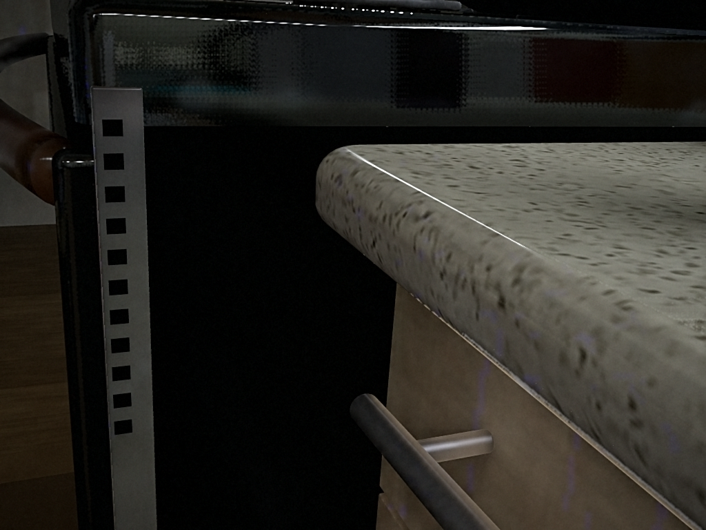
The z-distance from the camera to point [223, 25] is 0.272 metres.
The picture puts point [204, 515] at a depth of 0.337 metres.
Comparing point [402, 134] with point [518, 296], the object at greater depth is point [402, 134].
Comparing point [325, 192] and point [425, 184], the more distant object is point [325, 192].
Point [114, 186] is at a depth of 0.275 metres.
